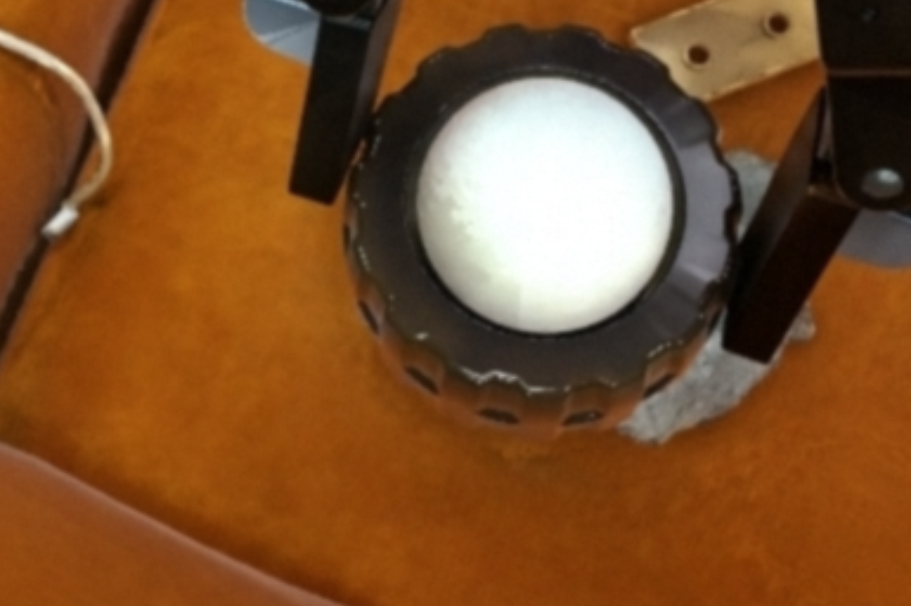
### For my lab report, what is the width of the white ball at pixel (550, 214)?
1.4 inches.

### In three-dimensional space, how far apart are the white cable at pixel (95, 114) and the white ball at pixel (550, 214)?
17.6 inches.

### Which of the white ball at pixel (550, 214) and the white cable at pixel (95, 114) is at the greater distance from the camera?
The white cable.

